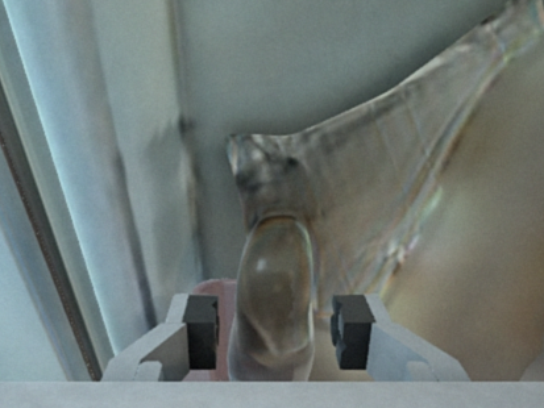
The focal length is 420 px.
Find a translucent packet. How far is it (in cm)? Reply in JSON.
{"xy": [262, 288], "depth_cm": 13.7}
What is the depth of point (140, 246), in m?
0.13
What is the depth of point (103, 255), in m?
0.13
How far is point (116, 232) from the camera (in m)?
0.12
